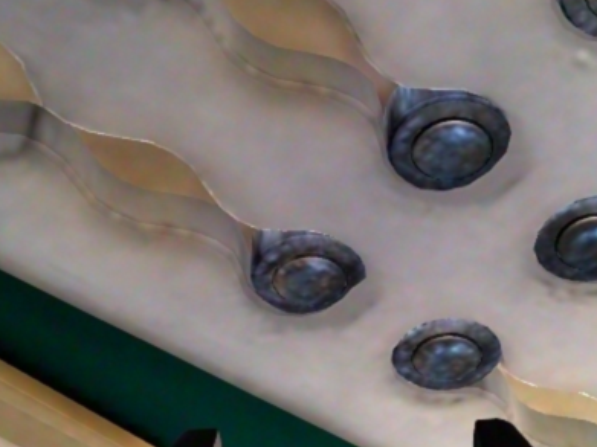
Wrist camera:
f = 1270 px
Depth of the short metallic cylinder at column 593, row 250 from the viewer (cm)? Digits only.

12.9

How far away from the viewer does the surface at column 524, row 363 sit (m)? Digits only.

0.141

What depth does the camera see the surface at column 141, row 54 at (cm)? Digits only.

11.3

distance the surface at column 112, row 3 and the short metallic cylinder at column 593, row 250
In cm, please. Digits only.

5.4

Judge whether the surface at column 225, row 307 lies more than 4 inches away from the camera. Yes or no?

yes

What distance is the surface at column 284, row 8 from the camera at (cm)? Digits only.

11.7

